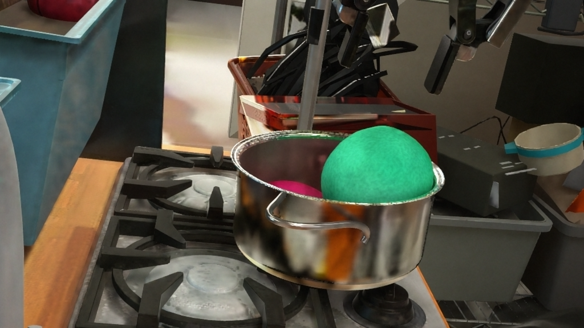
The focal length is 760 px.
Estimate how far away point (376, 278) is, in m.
0.418
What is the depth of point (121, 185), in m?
0.584
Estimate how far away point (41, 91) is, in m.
0.366
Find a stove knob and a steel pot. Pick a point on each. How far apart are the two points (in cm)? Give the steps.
Stove knob: at (393, 309), depth ≈ 43.8 cm
Steel pot: at (372, 241), depth ≈ 40.8 cm
Difference across the image ≈ 4.5 cm
Depth difference = 43.8 - 40.8 = 3.0 cm
Straight-line distance = √(difference across the image² + depth difference²) = √(4.5² + 3.0²) = 5.4 cm
